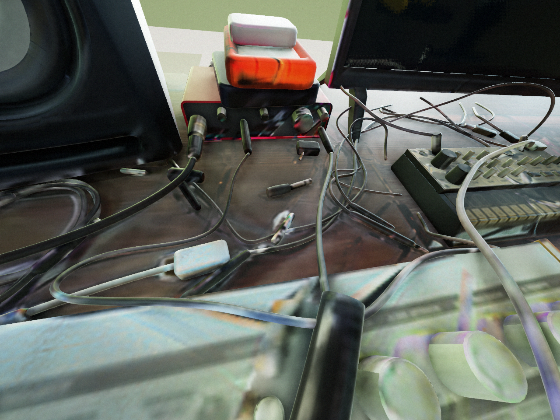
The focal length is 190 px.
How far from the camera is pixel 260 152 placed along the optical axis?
0.227 meters

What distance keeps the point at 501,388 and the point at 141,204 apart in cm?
19.8

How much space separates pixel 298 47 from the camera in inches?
7.60

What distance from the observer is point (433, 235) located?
157 mm

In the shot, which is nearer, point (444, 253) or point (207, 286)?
point (444, 253)

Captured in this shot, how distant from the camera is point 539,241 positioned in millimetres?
109

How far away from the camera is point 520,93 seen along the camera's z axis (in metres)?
0.302

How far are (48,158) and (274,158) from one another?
0.628ft

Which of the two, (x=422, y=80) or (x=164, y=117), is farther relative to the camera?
(x=422, y=80)

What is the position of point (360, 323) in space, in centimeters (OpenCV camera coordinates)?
(2.6, 3.6, 6.1)

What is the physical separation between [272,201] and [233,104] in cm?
10.2

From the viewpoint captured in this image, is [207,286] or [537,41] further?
[537,41]

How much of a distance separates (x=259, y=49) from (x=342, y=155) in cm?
14.1

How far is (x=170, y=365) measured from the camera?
63 mm

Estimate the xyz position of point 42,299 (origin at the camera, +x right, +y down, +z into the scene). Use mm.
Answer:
(-147, 56, 118)

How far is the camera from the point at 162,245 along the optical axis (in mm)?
136

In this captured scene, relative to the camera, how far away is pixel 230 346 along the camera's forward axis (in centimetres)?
6.8
